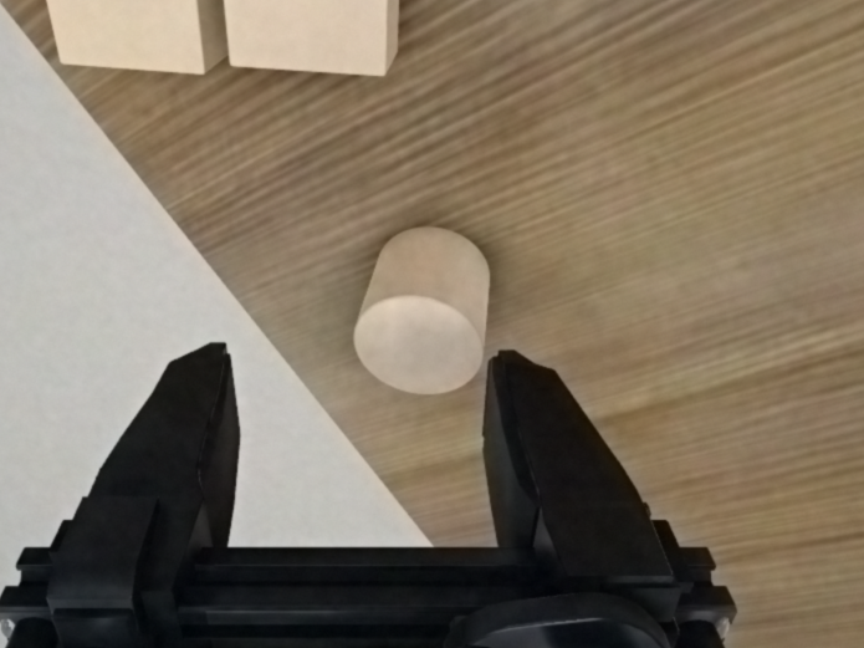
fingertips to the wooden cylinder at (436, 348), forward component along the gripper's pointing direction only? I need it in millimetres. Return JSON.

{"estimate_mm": 16}

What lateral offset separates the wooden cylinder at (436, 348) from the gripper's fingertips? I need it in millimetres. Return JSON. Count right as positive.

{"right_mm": 16}

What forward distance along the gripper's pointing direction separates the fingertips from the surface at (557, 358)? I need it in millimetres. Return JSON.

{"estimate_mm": 41}

